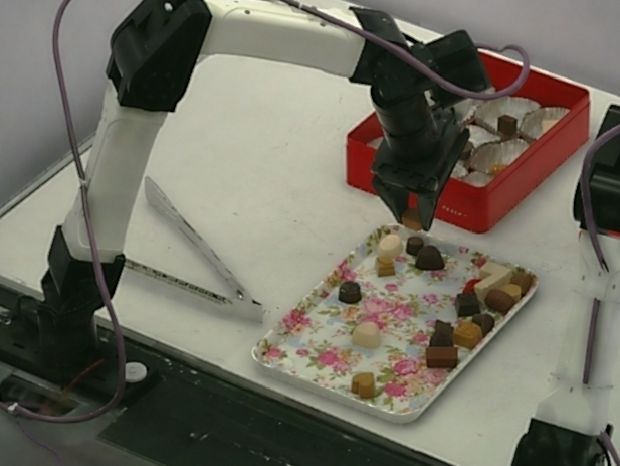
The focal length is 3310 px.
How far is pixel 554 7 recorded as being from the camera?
4052 mm

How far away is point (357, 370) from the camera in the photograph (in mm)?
3608

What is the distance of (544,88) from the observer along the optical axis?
3.979m

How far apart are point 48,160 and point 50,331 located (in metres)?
0.486

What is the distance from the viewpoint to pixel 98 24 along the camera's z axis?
4.022 metres

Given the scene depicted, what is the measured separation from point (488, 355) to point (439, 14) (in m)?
0.678

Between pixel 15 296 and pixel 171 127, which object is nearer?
pixel 15 296

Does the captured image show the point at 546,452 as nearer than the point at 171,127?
Yes

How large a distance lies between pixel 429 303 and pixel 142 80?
1.606 feet

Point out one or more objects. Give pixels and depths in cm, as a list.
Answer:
- red box (477, 211): 379.6 cm

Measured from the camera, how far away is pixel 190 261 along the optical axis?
3.788m

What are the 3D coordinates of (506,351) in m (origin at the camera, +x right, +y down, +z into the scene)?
(0.216, 0.130, 3.636)

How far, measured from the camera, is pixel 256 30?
3430mm

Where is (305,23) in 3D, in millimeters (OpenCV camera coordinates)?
(-4, -218, 3449)

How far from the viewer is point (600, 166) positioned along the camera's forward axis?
3.280 metres

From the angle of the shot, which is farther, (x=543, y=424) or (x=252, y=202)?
(x=252, y=202)

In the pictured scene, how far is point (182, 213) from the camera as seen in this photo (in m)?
3.864

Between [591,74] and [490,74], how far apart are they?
13.7cm
